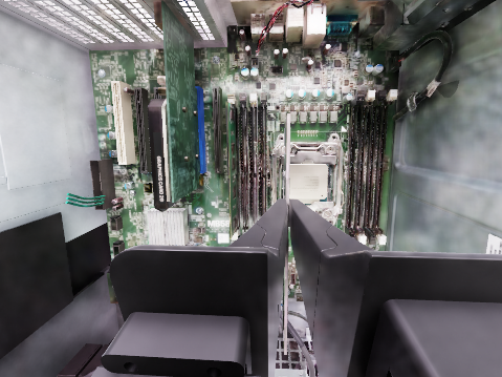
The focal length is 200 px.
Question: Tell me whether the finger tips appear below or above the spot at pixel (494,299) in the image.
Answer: above

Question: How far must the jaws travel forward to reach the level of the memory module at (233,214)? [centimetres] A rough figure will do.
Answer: 9

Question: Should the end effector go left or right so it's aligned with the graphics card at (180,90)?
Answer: left

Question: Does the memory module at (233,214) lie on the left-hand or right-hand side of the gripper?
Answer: left

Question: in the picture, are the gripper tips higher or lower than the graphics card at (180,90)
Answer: lower

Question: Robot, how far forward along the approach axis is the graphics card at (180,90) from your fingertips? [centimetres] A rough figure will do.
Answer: 8

